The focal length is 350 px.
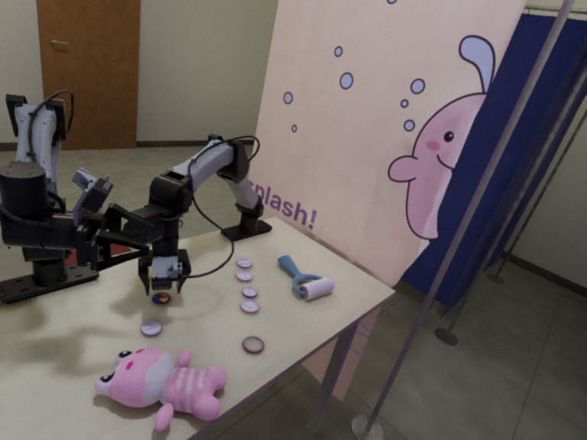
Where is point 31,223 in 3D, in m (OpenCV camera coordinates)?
(-0.375, 0.005, 0.502)

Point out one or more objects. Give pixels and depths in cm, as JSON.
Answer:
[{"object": "round brooch", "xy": [254, 343], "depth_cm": 81.1}, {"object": "pink plush toy", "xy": [154, 376], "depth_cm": 60.1}, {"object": "lint roller", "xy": [309, 292], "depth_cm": 98.6}]

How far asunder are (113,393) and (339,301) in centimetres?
63.0

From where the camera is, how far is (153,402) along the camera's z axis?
60.5cm

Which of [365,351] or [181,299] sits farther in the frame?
[365,351]

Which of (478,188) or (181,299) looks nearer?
(181,299)

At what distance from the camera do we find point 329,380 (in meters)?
1.310

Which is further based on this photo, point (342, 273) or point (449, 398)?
point (449, 398)

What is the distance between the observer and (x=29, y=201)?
50.9cm

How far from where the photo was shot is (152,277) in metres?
0.726

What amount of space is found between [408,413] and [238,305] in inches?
46.69

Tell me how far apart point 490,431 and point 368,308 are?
1170 mm

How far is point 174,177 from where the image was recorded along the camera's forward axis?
78.6 centimetres

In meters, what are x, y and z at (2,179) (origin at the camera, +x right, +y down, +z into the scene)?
(-0.404, -0.056, 0.487)

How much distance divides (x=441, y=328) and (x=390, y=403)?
0.789 meters

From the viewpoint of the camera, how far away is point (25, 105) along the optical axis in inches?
26.14

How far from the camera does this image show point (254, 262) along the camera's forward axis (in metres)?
1.128

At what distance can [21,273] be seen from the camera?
1893 millimetres
